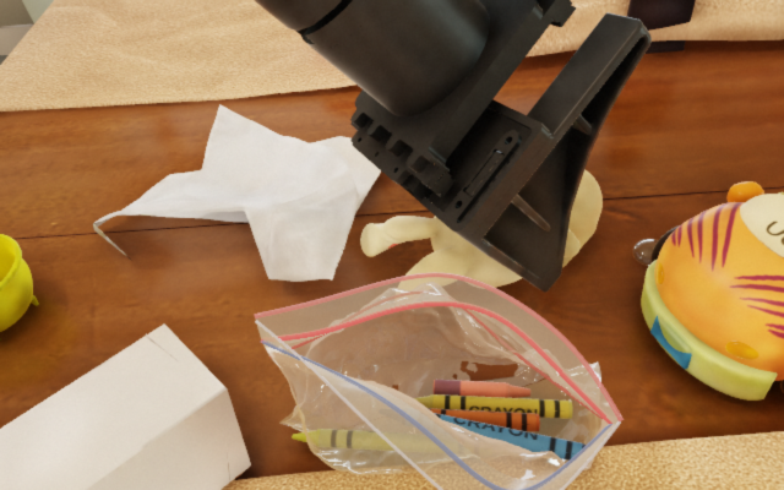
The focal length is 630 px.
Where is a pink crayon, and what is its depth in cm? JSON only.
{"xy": [447, 387], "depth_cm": 28.9}
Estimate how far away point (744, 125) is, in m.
0.418
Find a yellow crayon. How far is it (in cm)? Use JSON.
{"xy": [504, 406], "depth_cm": 28.0}
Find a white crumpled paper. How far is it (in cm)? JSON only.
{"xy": [245, 181], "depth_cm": 40.4}
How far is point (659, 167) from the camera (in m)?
0.397
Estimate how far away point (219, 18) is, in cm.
58.6
